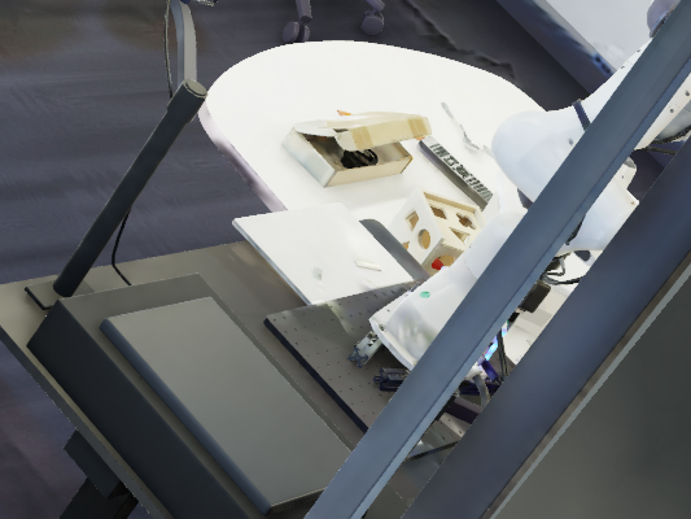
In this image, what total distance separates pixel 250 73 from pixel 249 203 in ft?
4.205

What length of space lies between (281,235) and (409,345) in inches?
11.78

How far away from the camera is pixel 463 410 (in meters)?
3.435

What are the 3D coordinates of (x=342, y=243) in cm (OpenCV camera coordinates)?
(-0.4, -2.6, 433.8)

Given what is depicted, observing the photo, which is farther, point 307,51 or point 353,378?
point 307,51

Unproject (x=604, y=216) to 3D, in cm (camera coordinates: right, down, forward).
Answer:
(38.2, -6.4, 399.1)

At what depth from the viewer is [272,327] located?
4.015m

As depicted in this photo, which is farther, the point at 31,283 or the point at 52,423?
the point at 52,423

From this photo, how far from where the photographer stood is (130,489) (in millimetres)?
3536

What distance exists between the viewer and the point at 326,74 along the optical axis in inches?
203.46

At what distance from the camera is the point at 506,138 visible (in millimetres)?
4040

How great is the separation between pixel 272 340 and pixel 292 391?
1.012 feet

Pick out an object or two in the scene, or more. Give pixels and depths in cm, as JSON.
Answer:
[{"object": "brown cardboard box", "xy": [366, 149], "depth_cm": 496.1}, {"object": "long thin rectangular bar", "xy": [479, 199], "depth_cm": 508.2}, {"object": "flat white square panel", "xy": [309, 241], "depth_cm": 427.7}]

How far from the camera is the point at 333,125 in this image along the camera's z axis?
4.810 meters

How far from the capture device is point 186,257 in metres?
4.043

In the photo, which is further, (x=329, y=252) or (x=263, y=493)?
(x=329, y=252)

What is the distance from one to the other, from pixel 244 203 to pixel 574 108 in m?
2.288

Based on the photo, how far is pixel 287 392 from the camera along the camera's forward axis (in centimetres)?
369.1
